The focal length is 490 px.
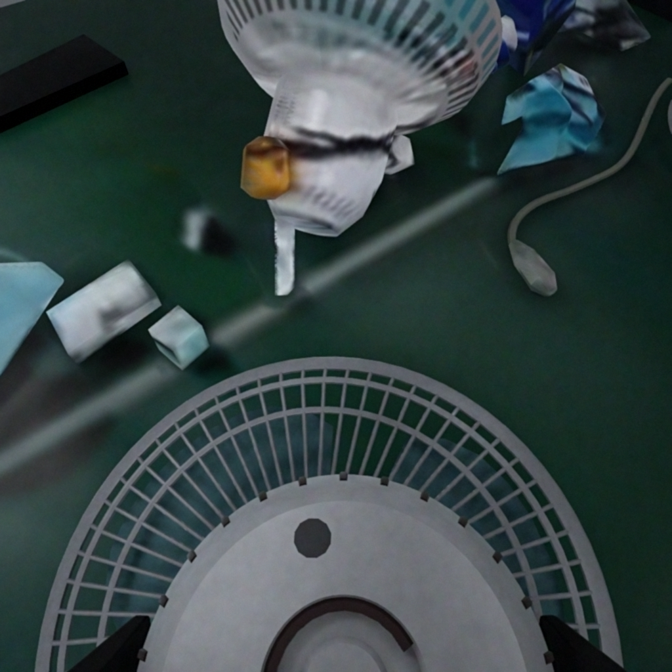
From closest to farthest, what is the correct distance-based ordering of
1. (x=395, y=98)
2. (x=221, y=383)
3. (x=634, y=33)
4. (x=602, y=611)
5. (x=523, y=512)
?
(x=602, y=611) → (x=523, y=512) → (x=221, y=383) → (x=395, y=98) → (x=634, y=33)

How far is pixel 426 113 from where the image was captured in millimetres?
348

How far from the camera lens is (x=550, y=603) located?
0.630 feet

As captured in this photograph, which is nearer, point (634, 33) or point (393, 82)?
point (393, 82)

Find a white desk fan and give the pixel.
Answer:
(217, 524)

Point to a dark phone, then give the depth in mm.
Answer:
(41, 82), 510 mm

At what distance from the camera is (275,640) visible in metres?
0.075

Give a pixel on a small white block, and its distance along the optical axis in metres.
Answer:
[109,304], 0.338 metres

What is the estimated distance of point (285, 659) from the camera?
7.5cm

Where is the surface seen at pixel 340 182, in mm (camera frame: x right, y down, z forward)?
(3, -101, 320)

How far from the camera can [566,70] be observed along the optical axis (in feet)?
1.589

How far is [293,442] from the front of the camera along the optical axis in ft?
0.758

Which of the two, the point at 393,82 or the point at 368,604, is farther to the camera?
the point at 393,82

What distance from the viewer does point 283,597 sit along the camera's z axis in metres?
0.077

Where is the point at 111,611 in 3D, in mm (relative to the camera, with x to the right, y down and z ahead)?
(-85, 104, 183)

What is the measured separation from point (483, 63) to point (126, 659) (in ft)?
1.183

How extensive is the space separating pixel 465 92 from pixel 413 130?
0.174 ft

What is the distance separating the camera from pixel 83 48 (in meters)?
0.552

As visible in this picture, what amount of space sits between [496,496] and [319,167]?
8.74 inches
